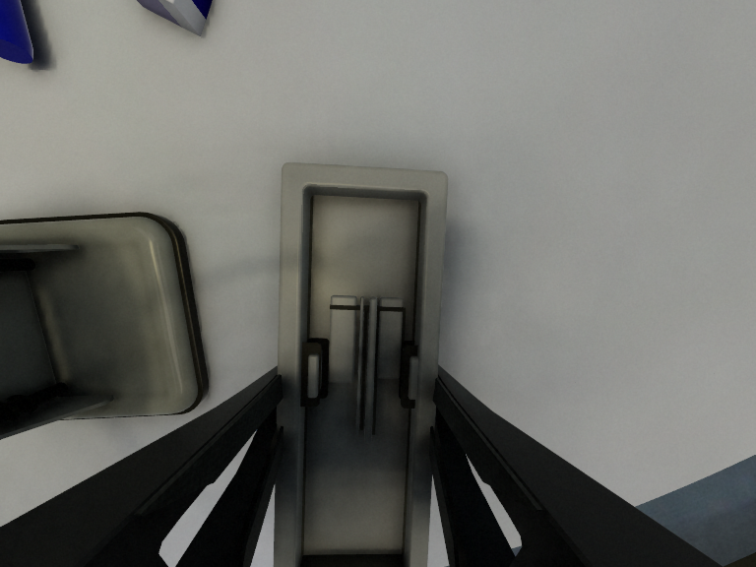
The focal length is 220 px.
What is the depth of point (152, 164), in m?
0.11
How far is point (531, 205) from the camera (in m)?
0.11
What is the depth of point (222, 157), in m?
0.11
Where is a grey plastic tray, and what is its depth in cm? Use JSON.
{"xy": [339, 239], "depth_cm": 8.6}
